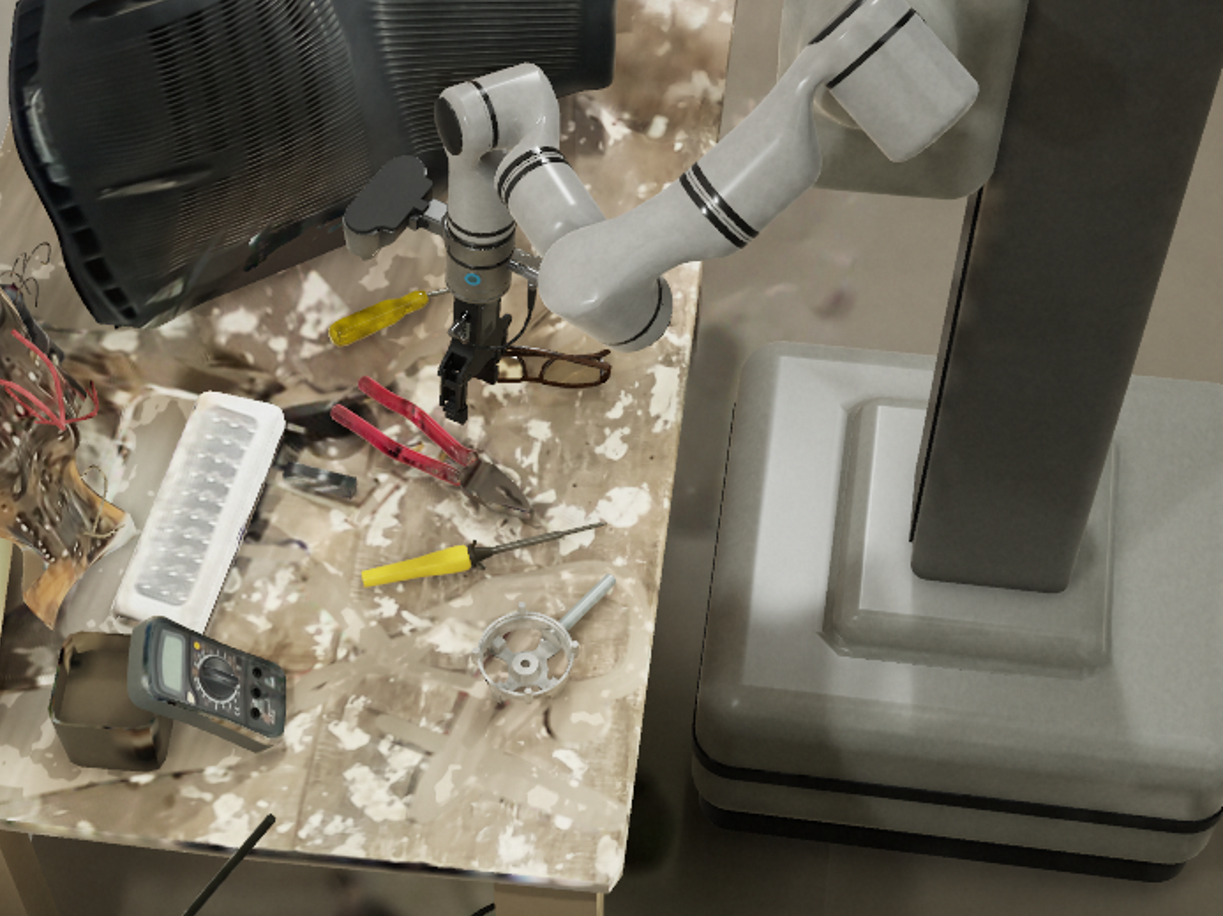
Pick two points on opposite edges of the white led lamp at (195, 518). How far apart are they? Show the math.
Physical size ≈ 8.6 cm
Endpoints: (153, 502), (243, 537)
Apparent size = √((243 − 153)² + (537 − 502)²) = 97 px
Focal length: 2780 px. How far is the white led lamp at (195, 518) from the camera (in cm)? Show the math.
Distance = focal length × physical size / apparent size = 2780 × 8.6 / 97 = 246.5 cm
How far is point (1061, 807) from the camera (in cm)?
287.1
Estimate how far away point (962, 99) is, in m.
1.971
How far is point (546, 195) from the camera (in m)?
2.111
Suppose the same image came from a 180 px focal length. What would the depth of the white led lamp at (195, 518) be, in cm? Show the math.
Distance = focal length × physical size / apparent size = 180 × 8.6 / 97 = 16.0 cm
